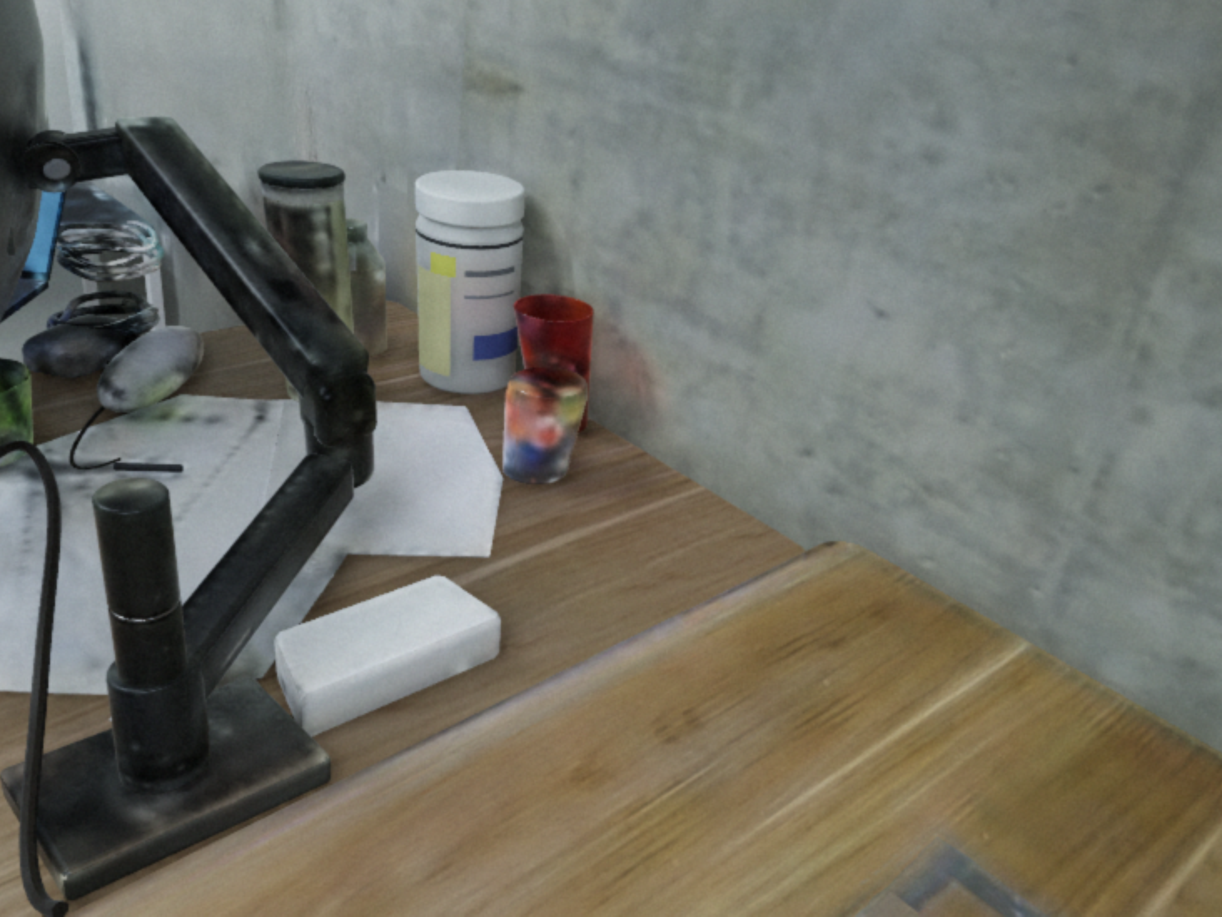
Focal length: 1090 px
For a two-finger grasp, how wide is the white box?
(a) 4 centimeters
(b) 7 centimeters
b
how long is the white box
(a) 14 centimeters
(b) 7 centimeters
a
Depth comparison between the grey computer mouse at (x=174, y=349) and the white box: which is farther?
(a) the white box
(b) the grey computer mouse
b
